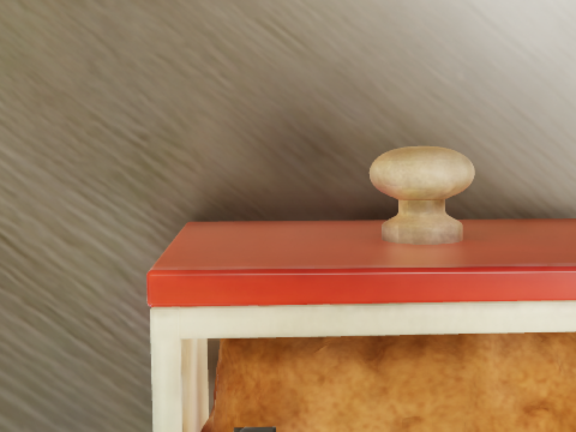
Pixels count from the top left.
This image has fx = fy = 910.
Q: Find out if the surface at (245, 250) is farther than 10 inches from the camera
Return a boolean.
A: False
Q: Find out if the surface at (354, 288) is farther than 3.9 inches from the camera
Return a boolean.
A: True
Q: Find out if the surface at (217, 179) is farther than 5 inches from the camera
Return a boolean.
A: True
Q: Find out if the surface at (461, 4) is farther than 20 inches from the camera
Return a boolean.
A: False
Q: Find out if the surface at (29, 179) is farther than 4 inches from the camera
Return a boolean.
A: True
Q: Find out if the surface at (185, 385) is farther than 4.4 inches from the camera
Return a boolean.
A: True
